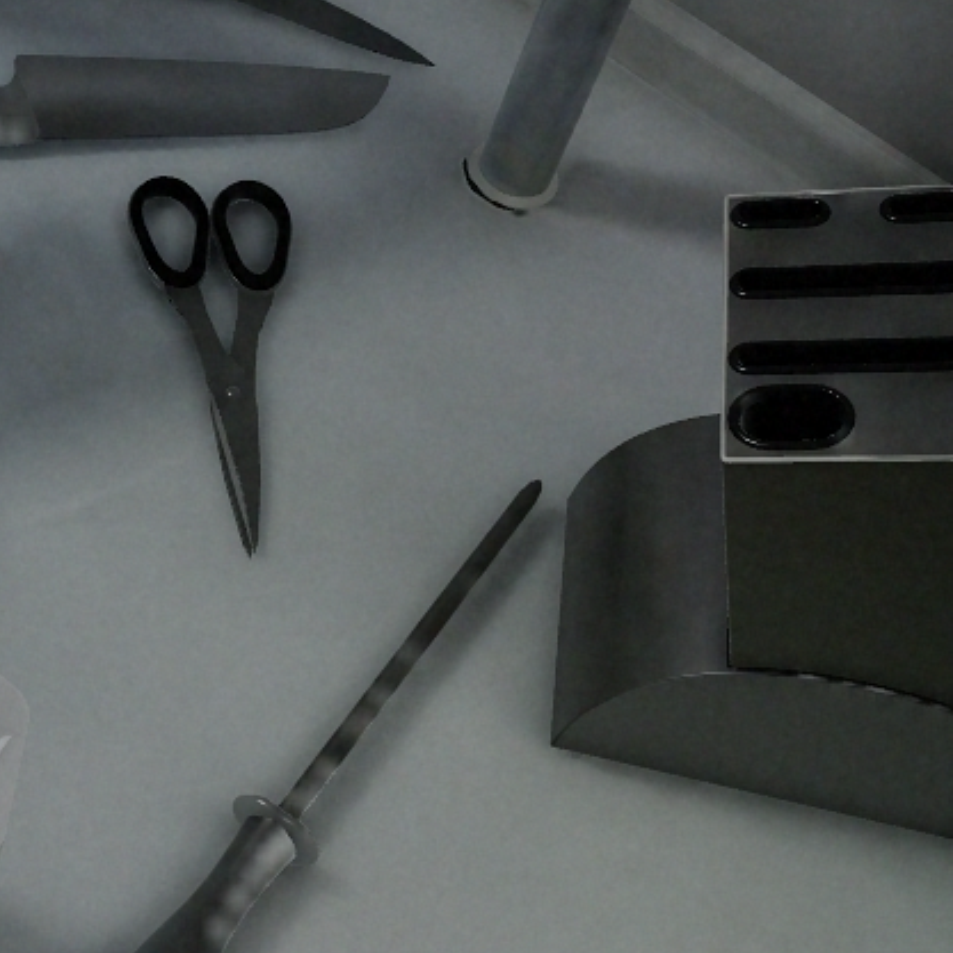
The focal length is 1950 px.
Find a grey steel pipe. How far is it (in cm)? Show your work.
Location: (565, 30)
Opposite edges: (526, 36), (600, 69)
Size in pixels = √((600 - 526)² + (69 - 36)²) = 81 px
Physical size ≈ 3.3 cm
Distance from the camera = focal length × physical size / size in pixels = 1950 × 3.3 / 81 = 79.4 cm
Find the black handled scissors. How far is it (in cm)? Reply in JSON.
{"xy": [241, 385], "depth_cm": 76.3}
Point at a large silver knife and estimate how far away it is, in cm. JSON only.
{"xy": [39, 99], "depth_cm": 82.7}
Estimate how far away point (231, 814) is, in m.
0.666
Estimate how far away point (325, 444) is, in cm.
76.2
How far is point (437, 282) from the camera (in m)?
0.820
